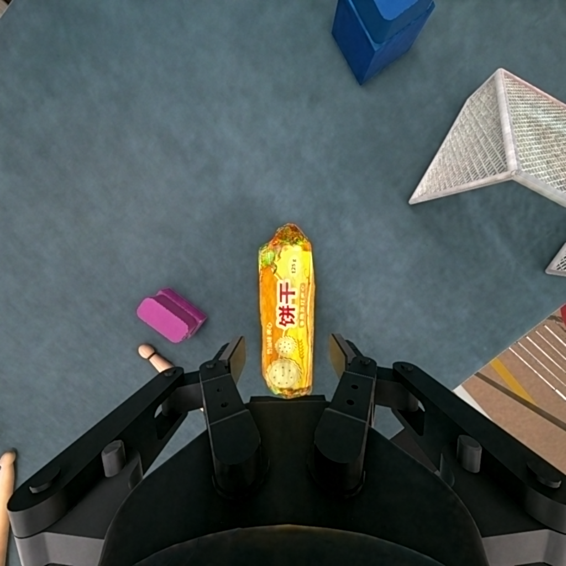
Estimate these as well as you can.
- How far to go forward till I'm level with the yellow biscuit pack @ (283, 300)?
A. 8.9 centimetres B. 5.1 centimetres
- B. 5.1 centimetres
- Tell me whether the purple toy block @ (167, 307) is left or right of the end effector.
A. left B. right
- A. left
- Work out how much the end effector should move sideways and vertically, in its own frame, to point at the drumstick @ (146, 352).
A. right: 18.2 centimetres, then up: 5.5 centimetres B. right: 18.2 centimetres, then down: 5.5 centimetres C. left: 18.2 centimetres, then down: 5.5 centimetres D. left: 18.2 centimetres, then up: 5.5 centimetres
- C. left: 18.2 centimetres, then down: 5.5 centimetres
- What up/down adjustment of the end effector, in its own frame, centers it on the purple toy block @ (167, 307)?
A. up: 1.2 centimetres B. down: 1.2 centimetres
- A. up: 1.2 centimetres
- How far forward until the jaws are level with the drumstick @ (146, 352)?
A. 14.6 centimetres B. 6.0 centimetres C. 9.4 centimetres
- C. 9.4 centimetres
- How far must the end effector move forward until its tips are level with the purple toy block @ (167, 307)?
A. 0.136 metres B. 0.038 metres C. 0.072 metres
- C. 0.072 metres
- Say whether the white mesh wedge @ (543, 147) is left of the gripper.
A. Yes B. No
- B. No
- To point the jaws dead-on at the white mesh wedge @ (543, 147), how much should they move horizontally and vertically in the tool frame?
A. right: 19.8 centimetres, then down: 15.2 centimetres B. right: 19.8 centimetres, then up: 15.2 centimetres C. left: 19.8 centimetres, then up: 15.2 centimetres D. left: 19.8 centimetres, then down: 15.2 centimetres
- B. right: 19.8 centimetres, then up: 15.2 centimetres
